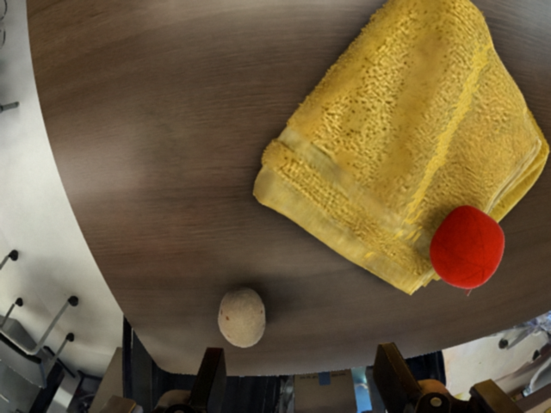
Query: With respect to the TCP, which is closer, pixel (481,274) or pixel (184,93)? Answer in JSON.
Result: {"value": "pixel (481,274)"}
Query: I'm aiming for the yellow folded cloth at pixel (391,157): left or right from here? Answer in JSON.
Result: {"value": "right"}
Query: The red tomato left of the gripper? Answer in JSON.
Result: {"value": false}
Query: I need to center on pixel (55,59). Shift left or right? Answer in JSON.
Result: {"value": "left"}
